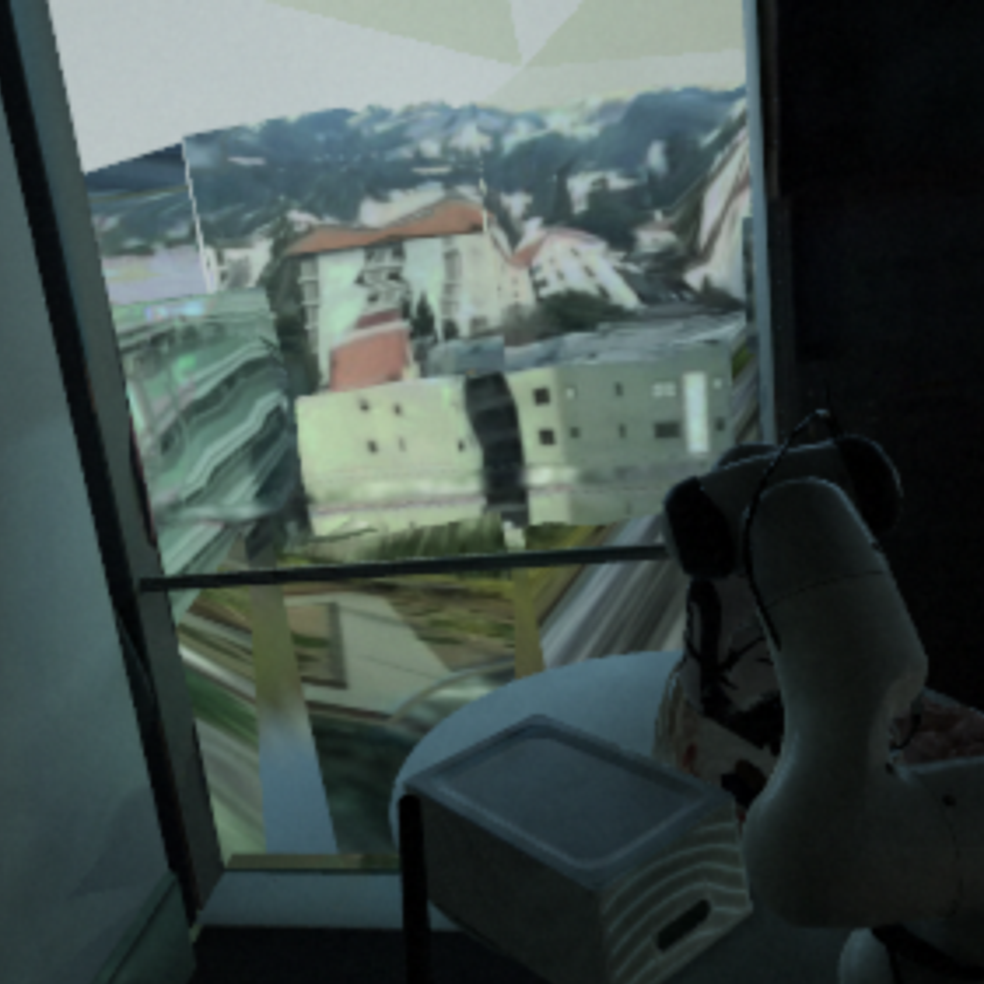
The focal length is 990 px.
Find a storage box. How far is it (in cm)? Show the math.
Position in the image: (513, 810)
Edge pixels: (452, 756), (717, 941)
Apparent size = √((717 - 452)² + (941 - 756)²) = 323 px
Actual size ≈ 40.5 cm
Distance = focal length × actual size / apparent size = 990 × 40.5 / 323 = 124.1 cm
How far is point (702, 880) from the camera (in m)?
1.194
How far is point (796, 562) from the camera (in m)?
0.805
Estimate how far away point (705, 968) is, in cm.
117.5
